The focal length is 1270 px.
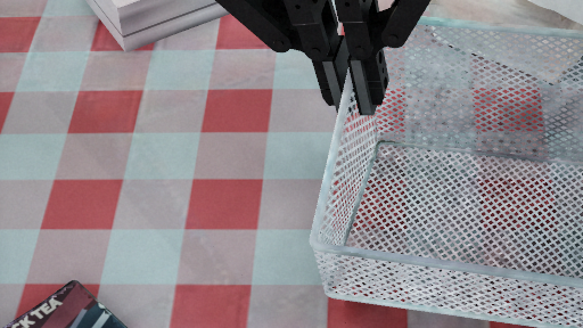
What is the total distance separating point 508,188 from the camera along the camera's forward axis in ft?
2.31

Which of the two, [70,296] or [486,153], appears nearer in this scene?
[70,296]

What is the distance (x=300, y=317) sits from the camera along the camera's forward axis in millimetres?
645

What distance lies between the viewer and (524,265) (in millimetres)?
631

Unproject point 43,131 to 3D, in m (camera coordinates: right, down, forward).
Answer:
(-0.150, -0.020, 0.765)

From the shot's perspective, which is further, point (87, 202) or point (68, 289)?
point (87, 202)

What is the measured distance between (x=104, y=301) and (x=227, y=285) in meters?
0.07

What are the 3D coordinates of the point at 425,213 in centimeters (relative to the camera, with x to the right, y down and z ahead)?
(7.0, 2.6, 66.4)

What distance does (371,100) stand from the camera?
0.64 meters

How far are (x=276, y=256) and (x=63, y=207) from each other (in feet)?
0.42

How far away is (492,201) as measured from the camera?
0.67 metres

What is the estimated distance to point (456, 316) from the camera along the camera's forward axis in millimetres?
639

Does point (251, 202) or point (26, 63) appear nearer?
point (251, 202)

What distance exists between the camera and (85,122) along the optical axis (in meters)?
0.77

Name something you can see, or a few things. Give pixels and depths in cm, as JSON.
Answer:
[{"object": "white wire mesh basket", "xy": [379, 257], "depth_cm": 59.5}]

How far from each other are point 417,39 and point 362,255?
0.13 m

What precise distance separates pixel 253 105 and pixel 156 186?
8.7 cm

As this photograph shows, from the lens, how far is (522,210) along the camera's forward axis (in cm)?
69.2
